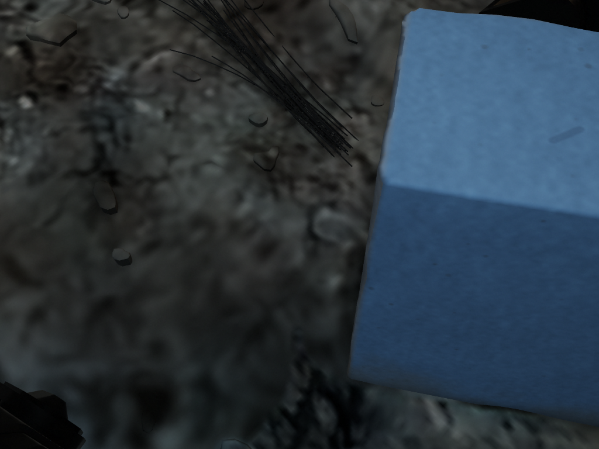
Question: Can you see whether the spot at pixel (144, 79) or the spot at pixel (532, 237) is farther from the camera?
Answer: spot at pixel (144, 79)

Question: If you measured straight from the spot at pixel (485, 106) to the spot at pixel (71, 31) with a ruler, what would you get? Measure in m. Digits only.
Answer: 0.426

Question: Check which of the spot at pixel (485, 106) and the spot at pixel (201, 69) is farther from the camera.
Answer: spot at pixel (201, 69)

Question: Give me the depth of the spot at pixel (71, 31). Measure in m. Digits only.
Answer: 0.534

